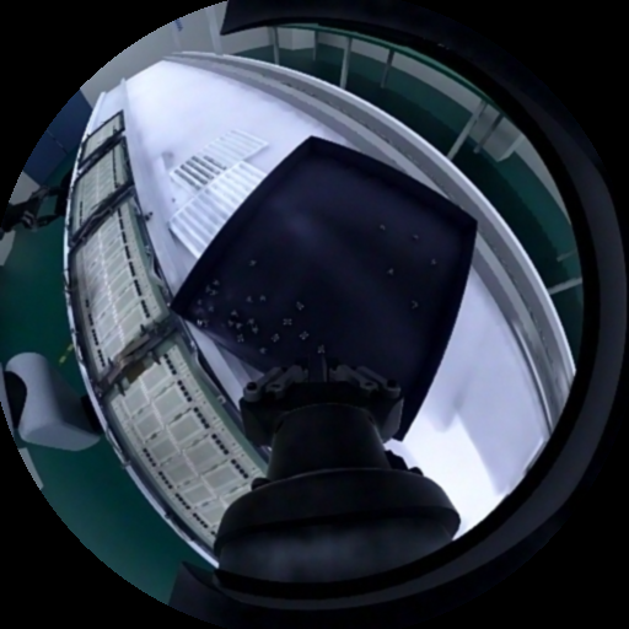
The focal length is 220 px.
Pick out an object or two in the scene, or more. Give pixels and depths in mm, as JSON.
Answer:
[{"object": "white ribbed tray", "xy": [209, 160], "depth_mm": 399}, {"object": "circuit board panel", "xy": [113, 166], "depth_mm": 349}, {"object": "shallow black parts bin", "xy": [333, 250], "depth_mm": 300}, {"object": "long grey rail", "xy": [522, 308], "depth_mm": 325}, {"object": "pale rectangular panel", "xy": [238, 467], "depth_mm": 243}]

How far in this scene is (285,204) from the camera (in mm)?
313

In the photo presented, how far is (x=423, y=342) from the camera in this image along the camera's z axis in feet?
0.917

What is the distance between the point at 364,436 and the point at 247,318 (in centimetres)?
23.5

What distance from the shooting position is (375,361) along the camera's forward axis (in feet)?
0.894

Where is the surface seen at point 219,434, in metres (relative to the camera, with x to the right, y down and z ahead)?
(-0.128, 0.161, 0.255)

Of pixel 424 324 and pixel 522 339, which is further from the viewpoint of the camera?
pixel 522 339

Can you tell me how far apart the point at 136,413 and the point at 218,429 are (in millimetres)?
150

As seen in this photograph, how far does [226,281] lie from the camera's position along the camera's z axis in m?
0.286

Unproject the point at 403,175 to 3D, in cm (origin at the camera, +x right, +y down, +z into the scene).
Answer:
(14.6, -22.8, 29.9)

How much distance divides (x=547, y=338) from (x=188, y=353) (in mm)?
764

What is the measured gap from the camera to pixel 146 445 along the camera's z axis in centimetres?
24.1

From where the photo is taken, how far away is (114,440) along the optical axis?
232mm

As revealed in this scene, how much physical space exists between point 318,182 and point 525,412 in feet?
2.149

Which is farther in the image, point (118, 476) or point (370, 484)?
point (118, 476)

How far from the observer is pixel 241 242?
0.298 meters

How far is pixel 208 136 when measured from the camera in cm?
43.7

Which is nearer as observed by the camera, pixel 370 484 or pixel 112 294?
pixel 370 484
